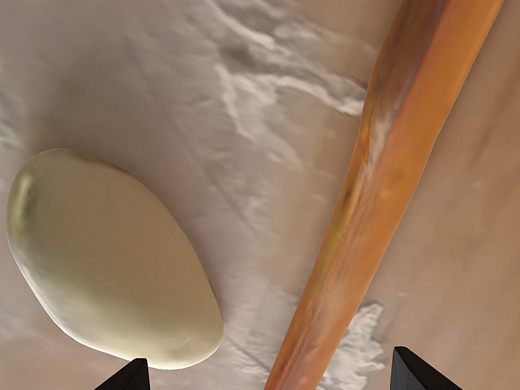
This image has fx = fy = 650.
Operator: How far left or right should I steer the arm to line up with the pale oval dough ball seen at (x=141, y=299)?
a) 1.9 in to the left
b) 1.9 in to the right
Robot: a
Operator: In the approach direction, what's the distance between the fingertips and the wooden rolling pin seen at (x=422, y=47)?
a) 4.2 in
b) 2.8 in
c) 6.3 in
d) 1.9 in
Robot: b
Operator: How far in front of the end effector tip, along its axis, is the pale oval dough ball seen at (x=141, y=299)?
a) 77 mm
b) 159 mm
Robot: a
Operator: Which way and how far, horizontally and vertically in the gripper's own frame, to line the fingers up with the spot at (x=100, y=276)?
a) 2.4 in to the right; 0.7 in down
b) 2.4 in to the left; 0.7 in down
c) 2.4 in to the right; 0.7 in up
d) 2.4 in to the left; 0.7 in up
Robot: b
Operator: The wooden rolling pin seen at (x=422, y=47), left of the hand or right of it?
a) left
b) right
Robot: b
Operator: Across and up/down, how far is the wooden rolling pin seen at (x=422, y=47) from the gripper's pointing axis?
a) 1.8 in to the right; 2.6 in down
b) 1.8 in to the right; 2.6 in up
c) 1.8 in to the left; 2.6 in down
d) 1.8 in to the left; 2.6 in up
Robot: b
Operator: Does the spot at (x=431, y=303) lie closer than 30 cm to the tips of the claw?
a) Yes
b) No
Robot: a
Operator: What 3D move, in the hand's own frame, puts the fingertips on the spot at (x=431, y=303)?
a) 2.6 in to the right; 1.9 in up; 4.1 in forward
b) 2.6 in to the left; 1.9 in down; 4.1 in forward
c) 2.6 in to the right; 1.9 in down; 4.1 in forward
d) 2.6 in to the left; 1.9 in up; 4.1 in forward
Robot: c
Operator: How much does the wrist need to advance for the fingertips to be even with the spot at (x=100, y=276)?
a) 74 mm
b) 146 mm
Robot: a
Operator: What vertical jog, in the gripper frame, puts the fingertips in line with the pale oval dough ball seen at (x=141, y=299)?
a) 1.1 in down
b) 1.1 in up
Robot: a
